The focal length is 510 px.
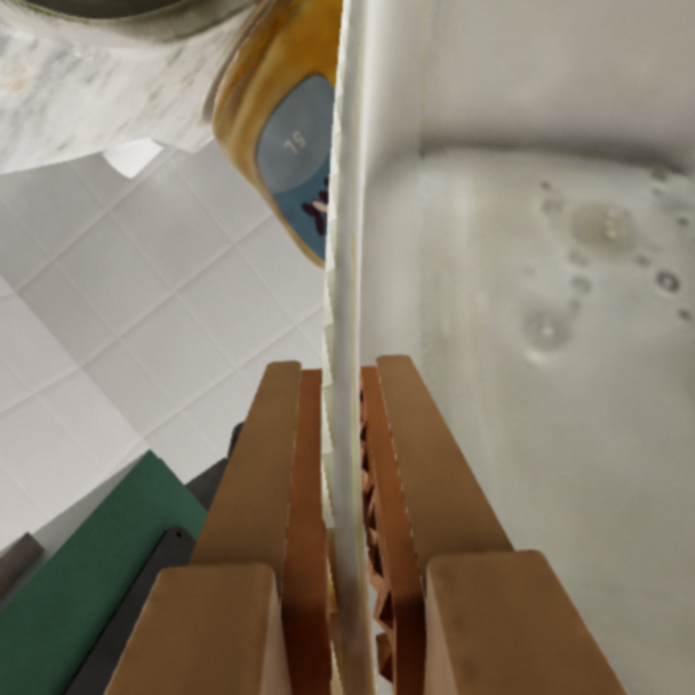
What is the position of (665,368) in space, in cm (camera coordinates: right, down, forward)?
(8.6, 0.6, 14.2)

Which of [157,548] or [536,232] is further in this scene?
[157,548]

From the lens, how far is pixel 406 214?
154 millimetres

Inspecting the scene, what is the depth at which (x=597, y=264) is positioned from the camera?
0.154 meters

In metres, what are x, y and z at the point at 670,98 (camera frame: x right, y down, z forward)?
(0.094, -0.073, 0.153)

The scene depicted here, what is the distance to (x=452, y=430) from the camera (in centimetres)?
12.9

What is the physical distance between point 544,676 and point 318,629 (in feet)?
0.049

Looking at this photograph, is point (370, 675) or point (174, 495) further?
point (174, 495)

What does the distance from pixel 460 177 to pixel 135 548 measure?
0.950 ft

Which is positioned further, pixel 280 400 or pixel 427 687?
pixel 280 400

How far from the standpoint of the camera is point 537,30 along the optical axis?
5.30 inches

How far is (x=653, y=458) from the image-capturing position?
0.431 feet

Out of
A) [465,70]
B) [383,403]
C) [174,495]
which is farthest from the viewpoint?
[174,495]

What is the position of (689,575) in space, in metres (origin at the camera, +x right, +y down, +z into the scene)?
(0.078, 0.053, 0.121)

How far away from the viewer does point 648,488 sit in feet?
0.421

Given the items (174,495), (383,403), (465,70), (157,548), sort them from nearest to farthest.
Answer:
(383,403) → (465,70) → (157,548) → (174,495)

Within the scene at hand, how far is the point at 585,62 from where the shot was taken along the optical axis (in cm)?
14.3

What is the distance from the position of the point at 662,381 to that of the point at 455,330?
0.185ft

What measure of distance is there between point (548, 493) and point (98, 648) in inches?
9.58

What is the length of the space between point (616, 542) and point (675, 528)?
0.051ft

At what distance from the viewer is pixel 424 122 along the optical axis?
155 millimetres

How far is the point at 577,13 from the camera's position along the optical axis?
131 mm

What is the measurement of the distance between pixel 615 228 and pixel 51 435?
4.118 feet
